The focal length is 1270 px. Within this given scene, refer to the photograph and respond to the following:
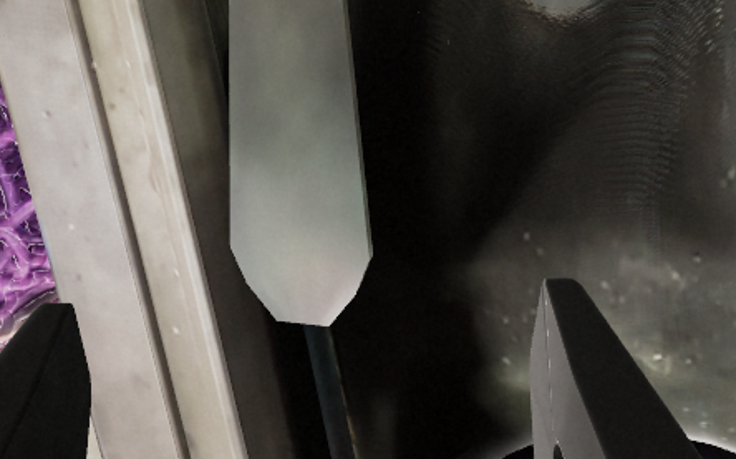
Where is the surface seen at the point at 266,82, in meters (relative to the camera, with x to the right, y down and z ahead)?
(-0.010, -0.015, 0.129)

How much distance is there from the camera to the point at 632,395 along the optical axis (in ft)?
0.326

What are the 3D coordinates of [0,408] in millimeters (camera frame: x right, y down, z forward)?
(-29, 14, 102)

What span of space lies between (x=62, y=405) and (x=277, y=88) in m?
0.038

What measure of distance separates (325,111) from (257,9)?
12 millimetres

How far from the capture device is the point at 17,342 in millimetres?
112

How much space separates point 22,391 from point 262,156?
39 millimetres

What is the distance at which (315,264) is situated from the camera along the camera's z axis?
0.137 metres

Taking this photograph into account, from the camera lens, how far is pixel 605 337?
107mm

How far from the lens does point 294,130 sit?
0.131 m

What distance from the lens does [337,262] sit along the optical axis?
13.6cm

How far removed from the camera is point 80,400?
0.123 m

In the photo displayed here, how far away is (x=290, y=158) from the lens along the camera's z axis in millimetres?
132

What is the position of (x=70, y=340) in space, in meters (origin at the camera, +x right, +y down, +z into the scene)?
(-0.028, 0.010, 0.119)

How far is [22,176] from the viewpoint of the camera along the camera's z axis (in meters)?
0.761
